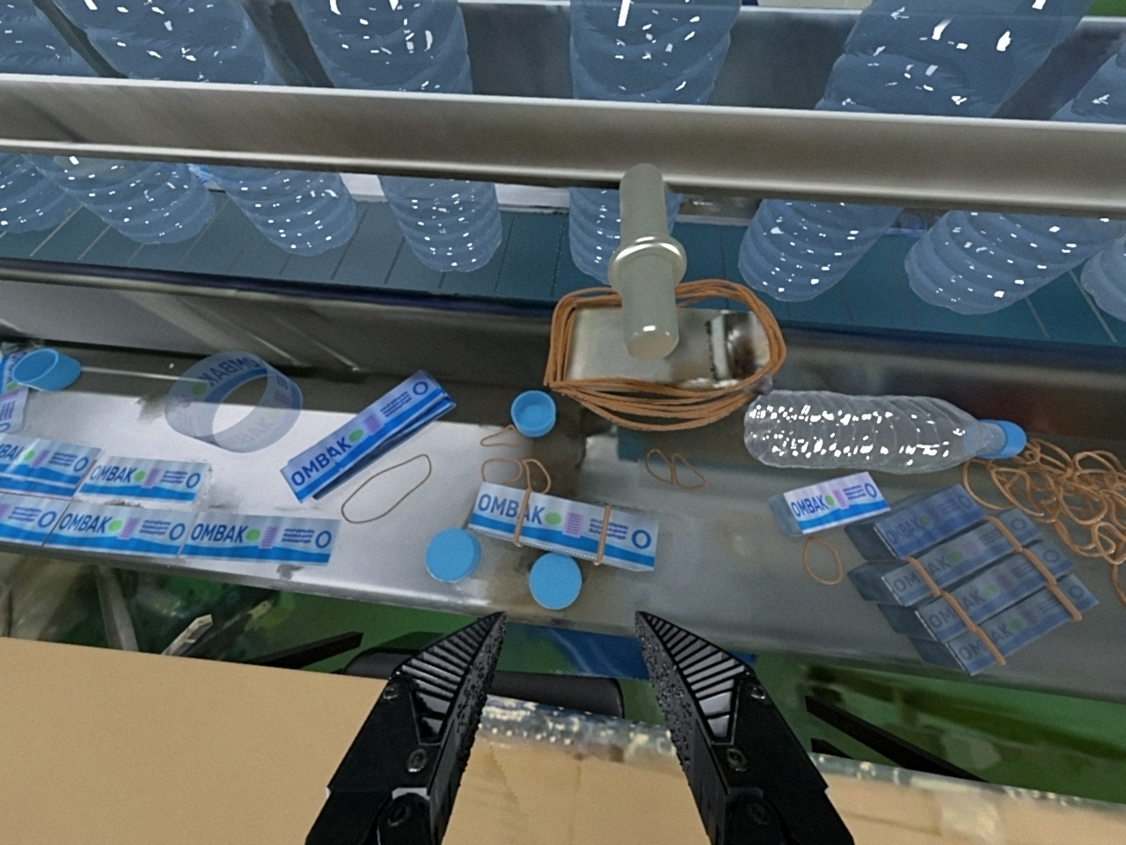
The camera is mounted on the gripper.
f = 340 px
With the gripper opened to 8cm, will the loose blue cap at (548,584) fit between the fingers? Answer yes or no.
yes

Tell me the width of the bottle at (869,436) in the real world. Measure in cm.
roughly 4.8cm

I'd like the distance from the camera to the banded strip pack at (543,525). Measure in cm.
21.0cm, roughly.

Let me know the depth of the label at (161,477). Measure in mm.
About 258mm.

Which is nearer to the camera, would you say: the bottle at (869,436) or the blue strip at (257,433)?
Pretty sure it's the bottle.

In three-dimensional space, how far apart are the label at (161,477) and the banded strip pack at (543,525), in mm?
It comes to 295mm.

